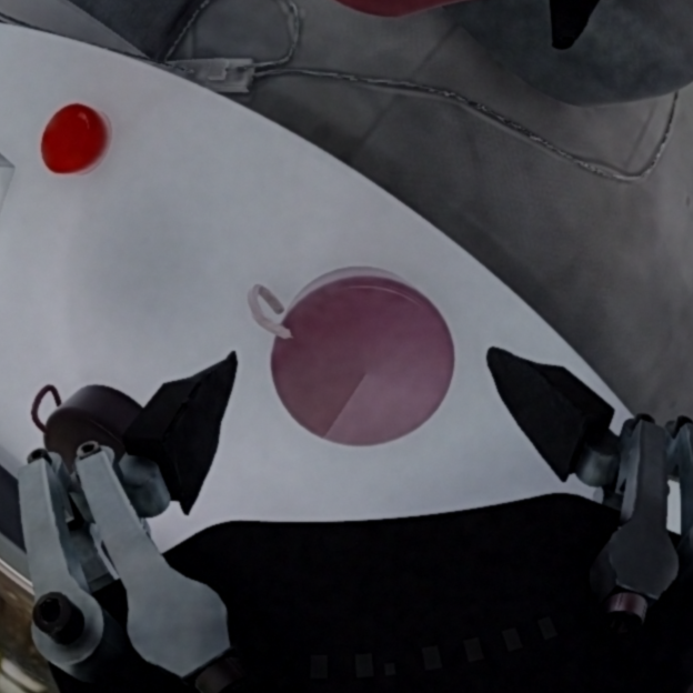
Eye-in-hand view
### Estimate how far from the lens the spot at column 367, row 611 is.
Close to 3.1 cm.

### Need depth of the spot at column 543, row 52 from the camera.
I'd estimate 27.0 cm.

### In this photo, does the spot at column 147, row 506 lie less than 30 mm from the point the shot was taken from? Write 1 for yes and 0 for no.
0

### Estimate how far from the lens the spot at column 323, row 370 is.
11.8 cm.

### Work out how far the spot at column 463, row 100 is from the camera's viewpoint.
Estimated at 42.0 cm.

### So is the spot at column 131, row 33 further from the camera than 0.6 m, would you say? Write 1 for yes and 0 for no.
0

